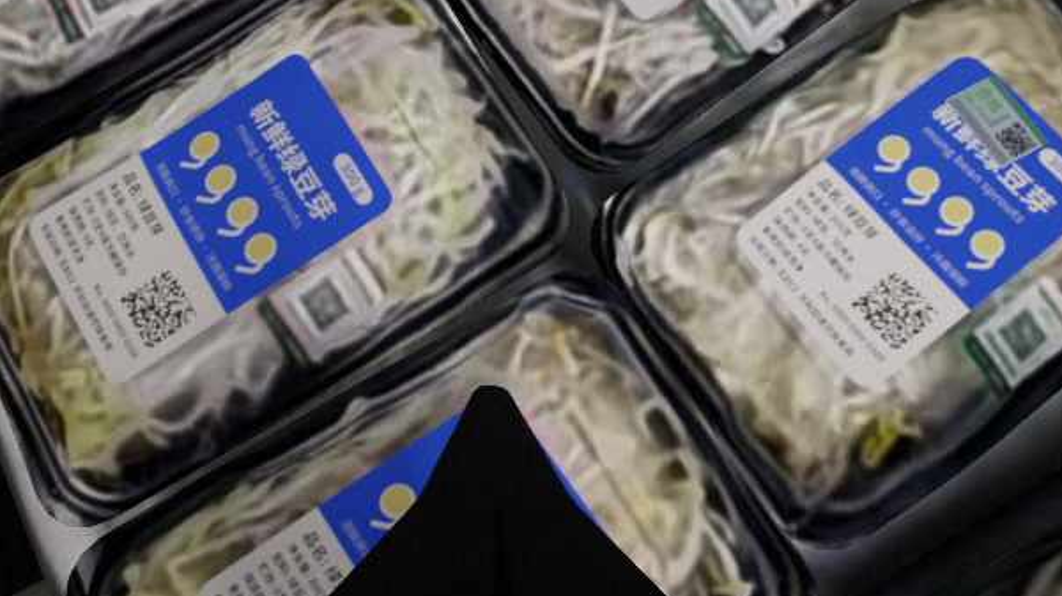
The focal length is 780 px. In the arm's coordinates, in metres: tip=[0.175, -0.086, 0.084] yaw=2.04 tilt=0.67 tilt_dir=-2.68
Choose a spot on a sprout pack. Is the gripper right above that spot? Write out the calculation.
Sprout pack: pixel (181, 257)
Where the gripper would land: (481, 388)
Offset right in the picture ≈ -0.091 m
Offset up in the picture ≈ 0.037 m
Picture right, in the arm's axes = (cos(yaw), sin(yaw)) = (cos(2.04), sin(2.04)) = (-0.452, 0.892)
Picture up, in the arm's axes = (-sin(yaw), cos(yaw)) = (-0.892, -0.452)
Move = offset right × picture right + offset up × picture up = -0.091 × (-0.452, 0.892) + 0.037 × (-0.892, -0.452) = (0.008, -0.098) m
New position = tip + move = (0.175, -0.086) + (0.008, -0.098) = (0.183, -0.184) m
Distance to move = √(0.008² + (-0.098)²) = 0.098 m
Lined up (within 0.02 m)? 0.098 ≥ 0.02, so no
